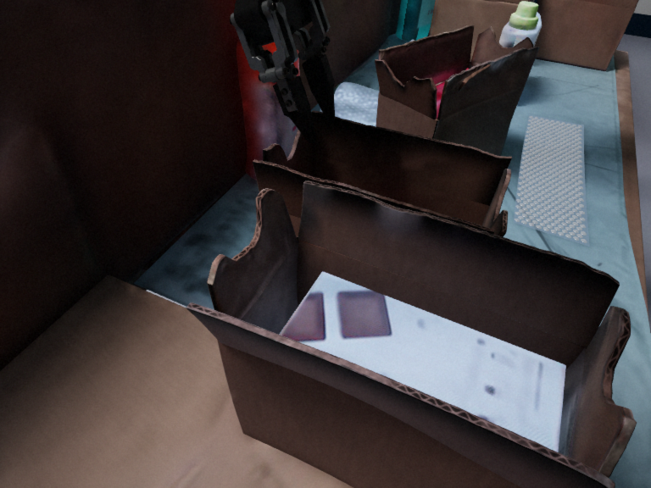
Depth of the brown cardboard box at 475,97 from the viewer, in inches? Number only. 23.3
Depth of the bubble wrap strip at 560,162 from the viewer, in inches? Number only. 29.9
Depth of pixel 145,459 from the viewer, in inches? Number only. 13.8
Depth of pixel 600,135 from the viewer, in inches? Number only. 32.9
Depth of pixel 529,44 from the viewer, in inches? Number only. 25.1
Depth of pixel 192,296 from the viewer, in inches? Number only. 20.5
